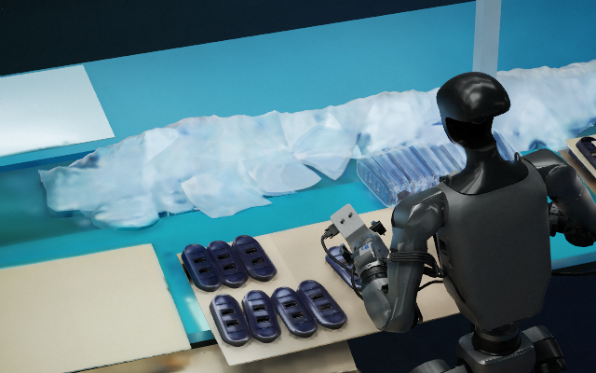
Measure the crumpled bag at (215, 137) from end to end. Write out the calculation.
True size ≈ 13.9 cm
Endpoints: (197, 116), (235, 161)
Size in pixels = √((235 - 197)² + (161 - 116)²) = 59 px
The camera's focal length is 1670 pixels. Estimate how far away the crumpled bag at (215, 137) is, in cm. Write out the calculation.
Distance from the camera = focal length × true size / size in pixels = 1670 × 13.9 / 59 = 393.4 cm
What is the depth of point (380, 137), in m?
3.833
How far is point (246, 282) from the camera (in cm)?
339.3
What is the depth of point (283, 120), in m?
3.843
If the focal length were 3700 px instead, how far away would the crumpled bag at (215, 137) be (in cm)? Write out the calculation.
Distance from the camera = focal length × true size / size in pixels = 3700 × 13.9 / 59 = 871.7 cm
